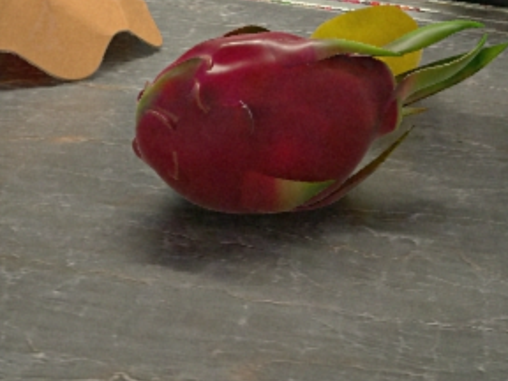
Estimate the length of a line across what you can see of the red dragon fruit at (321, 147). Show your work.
True span ≈ 8.1 cm
Edges: (320, 39), (323, 206)
Apparent span = √((323 - 320)² + (206 - 39)²) = 167 px
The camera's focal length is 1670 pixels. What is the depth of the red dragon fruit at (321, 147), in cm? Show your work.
Distance from the camera = focal length · true span / apparent span = 1670 · 8.1 / 167 = 81.0 cm
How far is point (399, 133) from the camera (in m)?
0.910
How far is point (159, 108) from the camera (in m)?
0.757
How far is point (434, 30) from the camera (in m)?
0.813
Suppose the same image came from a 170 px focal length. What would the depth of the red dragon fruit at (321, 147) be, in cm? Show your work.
Distance from the camera = focal length · true span / apparent span = 170 · 8.1 / 167 = 8.2 cm
